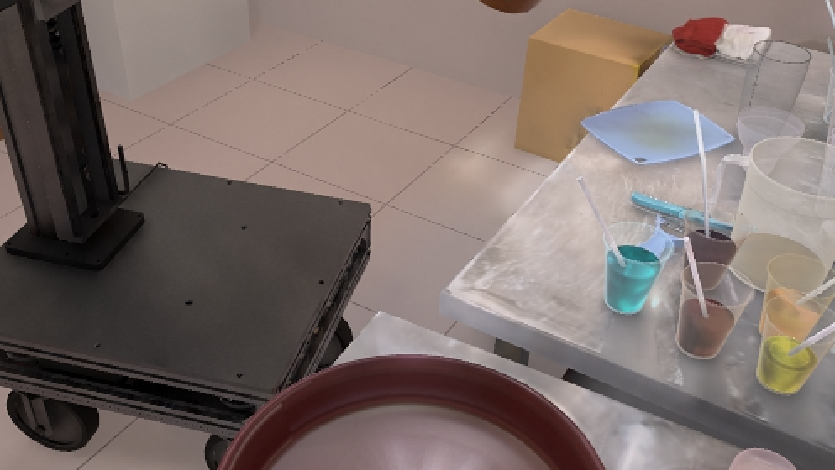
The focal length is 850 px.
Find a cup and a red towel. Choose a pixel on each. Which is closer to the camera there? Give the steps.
Cup: at (787, 323), depth ≈ 86.3 cm
Red towel: at (701, 29), depth ≈ 157.9 cm
Comparison: 86.3 < 157.9
Answer: cup
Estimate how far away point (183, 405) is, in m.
1.392
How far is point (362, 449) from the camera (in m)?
0.765
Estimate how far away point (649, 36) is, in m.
2.563
